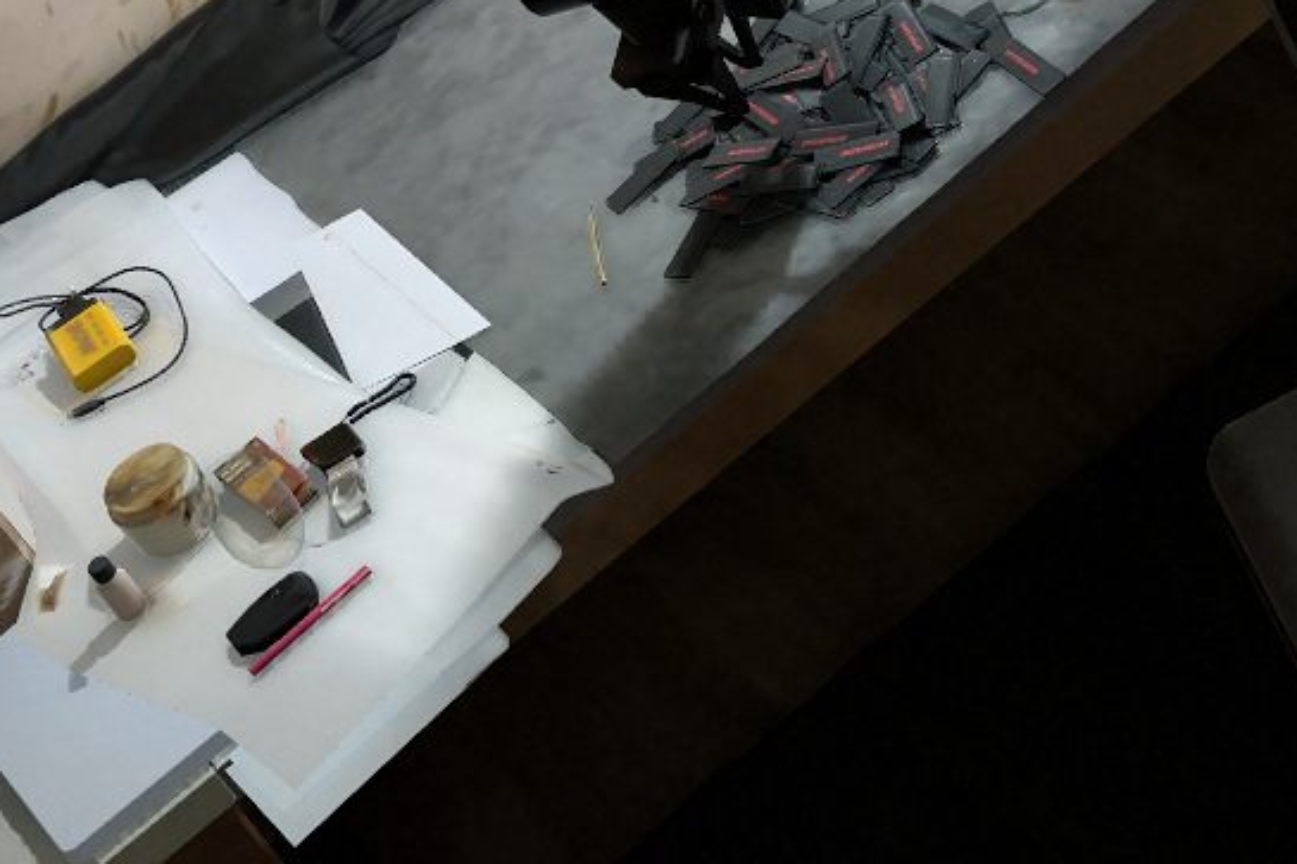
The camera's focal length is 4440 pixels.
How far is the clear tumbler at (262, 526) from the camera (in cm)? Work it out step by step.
True size ≈ 8.8 cm
Opposite edges: (214, 462), (290, 563)
Size in pixels = √((290 - 214)² + (563 - 462)²) = 126 px
Distance from the camera = focal length × true size / size in pixels = 4440 × 8.8 / 126 = 310.1 cm
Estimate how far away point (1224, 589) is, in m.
3.678
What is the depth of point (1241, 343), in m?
3.876
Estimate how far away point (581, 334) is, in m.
3.138
